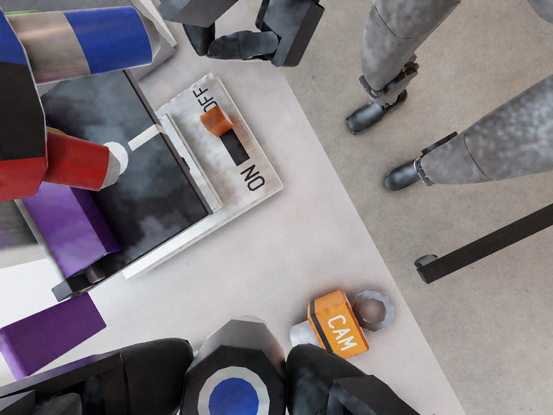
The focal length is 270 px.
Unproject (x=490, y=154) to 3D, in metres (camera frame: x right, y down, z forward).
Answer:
(0.265, -0.066, 0.331)

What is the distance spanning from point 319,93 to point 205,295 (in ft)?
2.86

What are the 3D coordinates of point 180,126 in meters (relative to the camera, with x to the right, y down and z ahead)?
(-0.074, -0.063, 0.207)

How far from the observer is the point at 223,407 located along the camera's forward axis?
7.5 cm

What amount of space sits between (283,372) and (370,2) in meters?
1.15

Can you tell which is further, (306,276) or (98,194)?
(306,276)

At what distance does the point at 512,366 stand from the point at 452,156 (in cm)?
94.2

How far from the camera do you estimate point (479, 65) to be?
2.850 ft

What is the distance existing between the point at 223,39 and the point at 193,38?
0.02 m

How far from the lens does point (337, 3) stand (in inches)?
36.08

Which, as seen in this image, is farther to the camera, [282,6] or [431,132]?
[431,132]

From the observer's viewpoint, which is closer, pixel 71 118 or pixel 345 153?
pixel 71 118

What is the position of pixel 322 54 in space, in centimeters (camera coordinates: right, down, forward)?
(16.0, -53.0, 92.9)

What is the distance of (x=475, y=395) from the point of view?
2.977ft

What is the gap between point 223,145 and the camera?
20.4 cm

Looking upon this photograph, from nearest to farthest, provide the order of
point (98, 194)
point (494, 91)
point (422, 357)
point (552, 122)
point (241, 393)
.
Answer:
1. point (241, 393)
2. point (98, 194)
3. point (422, 357)
4. point (552, 122)
5. point (494, 91)

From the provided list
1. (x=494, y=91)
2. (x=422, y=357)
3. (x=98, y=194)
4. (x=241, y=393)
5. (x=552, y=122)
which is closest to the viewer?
(x=241, y=393)

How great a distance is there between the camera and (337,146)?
0.93m

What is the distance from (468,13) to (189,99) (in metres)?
1.10

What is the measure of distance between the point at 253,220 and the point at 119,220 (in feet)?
0.36

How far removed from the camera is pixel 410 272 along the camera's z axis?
3.015ft

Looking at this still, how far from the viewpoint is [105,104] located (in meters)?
0.14

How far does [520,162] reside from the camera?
30.6 cm
